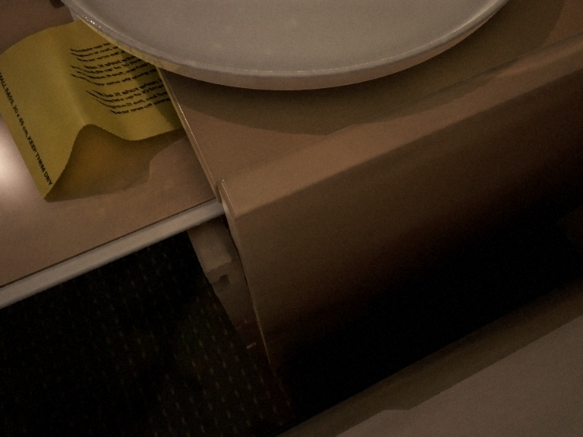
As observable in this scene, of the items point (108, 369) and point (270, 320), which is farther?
point (108, 369)

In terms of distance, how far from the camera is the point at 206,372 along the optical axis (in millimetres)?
847

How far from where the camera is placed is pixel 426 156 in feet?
0.721

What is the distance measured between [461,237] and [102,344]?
68.2cm

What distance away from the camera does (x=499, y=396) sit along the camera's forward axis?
177 mm

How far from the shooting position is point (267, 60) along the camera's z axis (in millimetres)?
207

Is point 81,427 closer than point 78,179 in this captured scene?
No

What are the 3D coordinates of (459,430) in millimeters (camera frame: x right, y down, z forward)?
(56, 70, 156)

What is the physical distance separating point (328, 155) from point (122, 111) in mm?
112

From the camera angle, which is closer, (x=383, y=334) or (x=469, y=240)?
(x=469, y=240)

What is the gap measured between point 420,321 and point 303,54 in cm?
78.4

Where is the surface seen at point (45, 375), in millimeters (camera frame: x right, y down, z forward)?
(-440, 281, 842)

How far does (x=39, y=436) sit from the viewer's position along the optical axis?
2.637 feet

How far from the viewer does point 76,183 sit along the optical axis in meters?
0.230

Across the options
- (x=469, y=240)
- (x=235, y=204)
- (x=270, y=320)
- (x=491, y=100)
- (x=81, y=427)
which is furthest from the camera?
(x=81, y=427)

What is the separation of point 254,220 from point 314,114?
0.054 meters

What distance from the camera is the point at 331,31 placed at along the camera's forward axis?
8.41 inches

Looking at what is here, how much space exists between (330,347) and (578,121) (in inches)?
25.89

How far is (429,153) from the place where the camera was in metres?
0.218

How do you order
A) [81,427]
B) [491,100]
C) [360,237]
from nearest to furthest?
[491,100] → [360,237] → [81,427]

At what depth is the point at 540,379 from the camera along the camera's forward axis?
169 millimetres

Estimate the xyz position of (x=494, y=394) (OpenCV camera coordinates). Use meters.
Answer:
(0.080, 0.069, 0.185)

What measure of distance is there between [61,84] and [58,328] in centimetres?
77.3
